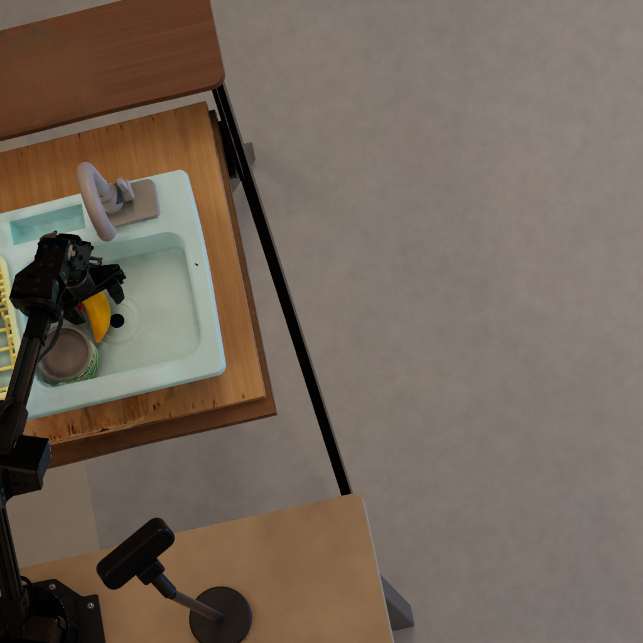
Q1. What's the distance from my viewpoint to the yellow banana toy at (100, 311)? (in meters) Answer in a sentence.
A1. I'd estimate 2.64 meters.

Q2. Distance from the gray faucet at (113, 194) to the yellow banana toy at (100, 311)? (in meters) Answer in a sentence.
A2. I'd say 0.15 meters.

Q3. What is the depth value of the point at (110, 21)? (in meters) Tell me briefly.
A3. About 2.68 meters.

